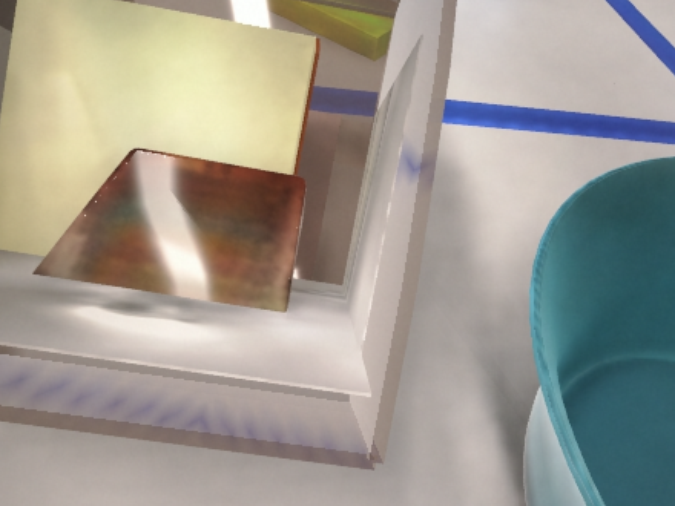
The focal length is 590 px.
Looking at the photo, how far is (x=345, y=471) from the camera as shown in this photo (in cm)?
16.3

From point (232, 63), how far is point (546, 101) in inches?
9.02

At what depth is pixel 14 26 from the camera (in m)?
0.153

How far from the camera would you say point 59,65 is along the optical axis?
154 mm

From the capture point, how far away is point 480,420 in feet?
0.590

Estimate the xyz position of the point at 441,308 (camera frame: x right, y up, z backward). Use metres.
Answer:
(0.037, -0.020, -0.209)

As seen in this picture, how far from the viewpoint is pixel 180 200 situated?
5.50 inches

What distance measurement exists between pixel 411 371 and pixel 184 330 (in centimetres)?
10.2

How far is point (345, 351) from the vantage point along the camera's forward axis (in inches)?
4.17

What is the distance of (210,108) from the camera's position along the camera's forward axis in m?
0.157

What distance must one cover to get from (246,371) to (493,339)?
0.447ft

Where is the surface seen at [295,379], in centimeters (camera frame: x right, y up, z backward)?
(-0.6, -1.8, -8.5)

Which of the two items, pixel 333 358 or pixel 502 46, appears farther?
pixel 502 46

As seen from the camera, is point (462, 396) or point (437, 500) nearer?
point (437, 500)

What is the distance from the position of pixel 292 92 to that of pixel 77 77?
0.183 ft

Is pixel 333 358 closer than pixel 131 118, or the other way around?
pixel 333 358

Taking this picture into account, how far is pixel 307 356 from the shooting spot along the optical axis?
9.9cm

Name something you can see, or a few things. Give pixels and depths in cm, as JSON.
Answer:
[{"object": "small brown block", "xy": [192, 224], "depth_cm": 13.8}]
